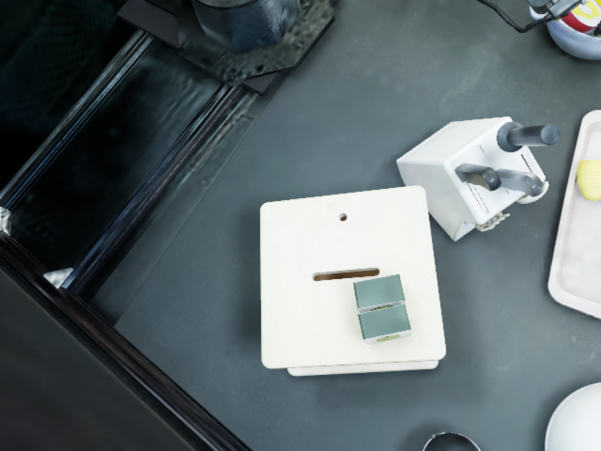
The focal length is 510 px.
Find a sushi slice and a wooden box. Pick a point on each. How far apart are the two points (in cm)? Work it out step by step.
Sushi slice: pixel (371, 327), depth ≈ 37.9 cm
Wooden box: pixel (294, 267), depth ≈ 44.7 cm
Offset in the image plane ≈ 7.0 cm
Depth offset = 44.7 - 37.9 = 6.8 cm
Distance = sqrt(offset in the image plane^2 + depth offset^2) = sqrt(7.0^2 + 6.8^2) = 9.8 cm
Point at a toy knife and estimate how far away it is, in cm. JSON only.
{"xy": [525, 178], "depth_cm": 38.0}
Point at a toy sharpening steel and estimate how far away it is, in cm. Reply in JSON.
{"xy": [511, 140], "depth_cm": 41.3}
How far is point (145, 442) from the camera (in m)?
0.43
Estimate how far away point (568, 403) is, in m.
0.45
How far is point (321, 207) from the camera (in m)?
0.46
